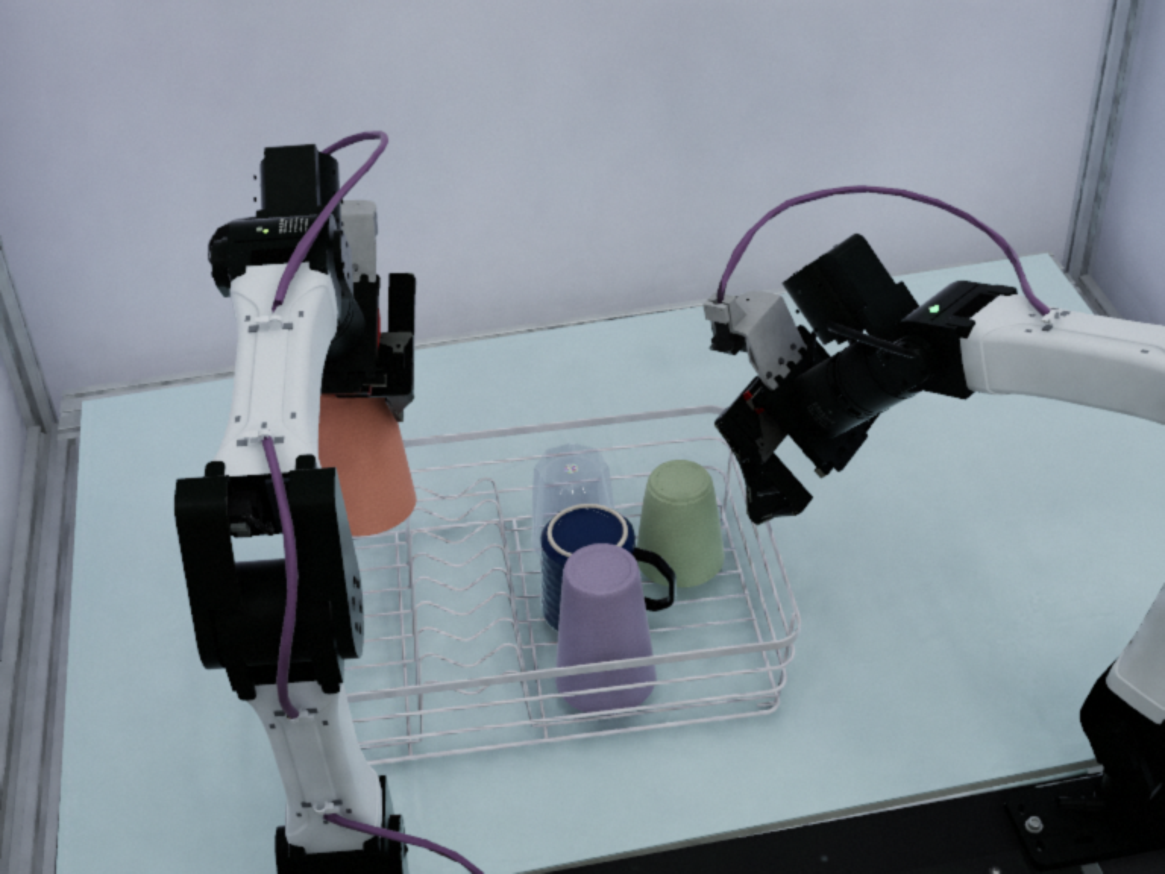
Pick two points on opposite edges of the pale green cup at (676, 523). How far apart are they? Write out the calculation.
Actual size: about 11.5 cm
Edges: (669, 461), (685, 587)
Size in pixels = sqrt((685 - 669)^2 + (587 - 461)^2) = 127 px
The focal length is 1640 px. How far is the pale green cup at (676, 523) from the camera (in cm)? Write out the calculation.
Depth = focal length * actual size / size in pixels = 1640 * 11.5 / 127 = 148.5 cm
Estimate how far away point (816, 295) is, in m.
1.230
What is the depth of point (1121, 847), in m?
1.267
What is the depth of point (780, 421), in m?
1.300
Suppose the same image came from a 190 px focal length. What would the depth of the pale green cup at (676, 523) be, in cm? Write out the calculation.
Depth = focal length * actual size / size in pixels = 190 * 11.5 / 127 = 17.2 cm
